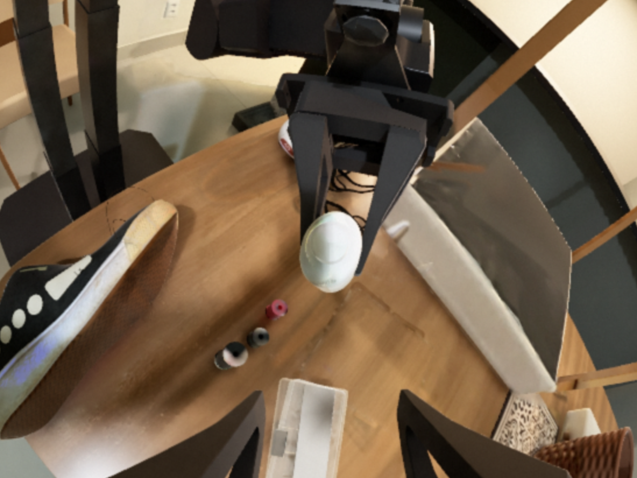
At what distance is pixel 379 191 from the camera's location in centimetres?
15.5

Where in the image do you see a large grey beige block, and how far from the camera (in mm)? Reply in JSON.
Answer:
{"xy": [474, 250], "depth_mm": 395}

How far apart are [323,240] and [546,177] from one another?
1.328 metres

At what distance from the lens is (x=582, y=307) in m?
1.153

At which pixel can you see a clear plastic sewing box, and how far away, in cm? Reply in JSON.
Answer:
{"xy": [320, 412], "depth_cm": 28.4}

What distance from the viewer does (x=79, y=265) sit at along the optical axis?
18.7cm

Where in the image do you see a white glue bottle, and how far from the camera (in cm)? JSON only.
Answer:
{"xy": [330, 236], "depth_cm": 13.1}

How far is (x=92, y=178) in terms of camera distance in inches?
30.65

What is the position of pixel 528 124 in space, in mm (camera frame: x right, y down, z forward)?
(814, -458, 994)

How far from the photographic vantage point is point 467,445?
6.0 centimetres

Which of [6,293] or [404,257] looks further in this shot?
[404,257]

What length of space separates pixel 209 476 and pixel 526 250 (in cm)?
58.0

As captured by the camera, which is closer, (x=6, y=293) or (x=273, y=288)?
(x=6, y=293)

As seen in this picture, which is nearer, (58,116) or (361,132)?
(361,132)

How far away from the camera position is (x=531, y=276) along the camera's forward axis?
450mm

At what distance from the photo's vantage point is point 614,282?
987 mm

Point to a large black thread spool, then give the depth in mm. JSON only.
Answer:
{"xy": [229, 352], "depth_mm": 239}

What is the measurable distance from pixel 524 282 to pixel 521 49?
358 millimetres

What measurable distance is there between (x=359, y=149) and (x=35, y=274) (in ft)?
0.875

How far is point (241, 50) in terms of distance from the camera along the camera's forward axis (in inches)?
13.19

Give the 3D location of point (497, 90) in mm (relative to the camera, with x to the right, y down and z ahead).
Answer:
(174, -147, 252)
